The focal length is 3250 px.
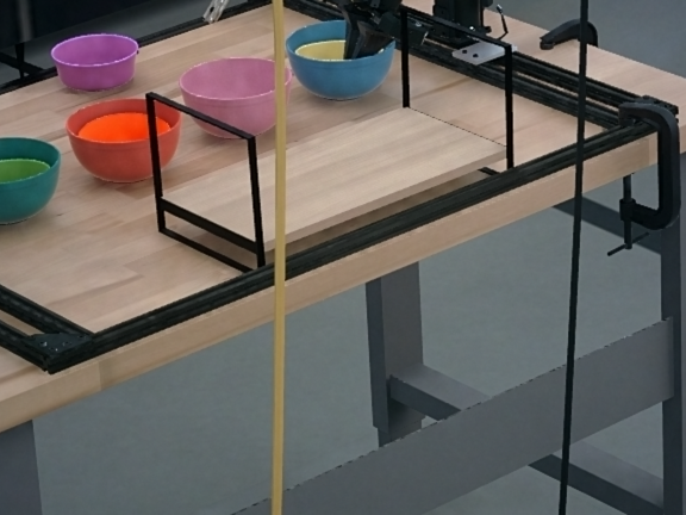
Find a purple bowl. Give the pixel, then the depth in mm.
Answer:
(118, 61), 4378 mm

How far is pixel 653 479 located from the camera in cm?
460.1

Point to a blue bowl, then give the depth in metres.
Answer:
(340, 88), 4.288 metres

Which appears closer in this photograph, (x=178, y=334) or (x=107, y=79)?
(x=178, y=334)

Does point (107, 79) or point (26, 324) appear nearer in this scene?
point (26, 324)

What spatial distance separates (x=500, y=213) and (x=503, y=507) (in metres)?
1.110

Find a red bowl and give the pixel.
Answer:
(130, 163)

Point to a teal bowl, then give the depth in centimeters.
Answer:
[35,198], 398.2 centimeters

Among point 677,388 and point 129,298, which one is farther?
point 677,388

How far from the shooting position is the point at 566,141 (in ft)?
13.674

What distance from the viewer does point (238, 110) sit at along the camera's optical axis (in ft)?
13.676

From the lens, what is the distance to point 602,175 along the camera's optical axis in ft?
13.524

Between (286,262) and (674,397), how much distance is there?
0.805 meters

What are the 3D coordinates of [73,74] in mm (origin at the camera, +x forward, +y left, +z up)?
(4385, 363, 246)

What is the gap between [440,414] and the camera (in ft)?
15.977

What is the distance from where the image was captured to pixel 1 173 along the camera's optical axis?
13.385ft

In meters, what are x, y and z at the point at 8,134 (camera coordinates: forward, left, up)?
(4.286, 0.440, 0.162)

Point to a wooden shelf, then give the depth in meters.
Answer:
[406,160], 4.024 meters

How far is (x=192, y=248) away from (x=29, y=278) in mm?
202

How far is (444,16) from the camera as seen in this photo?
439.0 cm

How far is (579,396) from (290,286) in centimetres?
61.7

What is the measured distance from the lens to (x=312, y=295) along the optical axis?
3.853 m
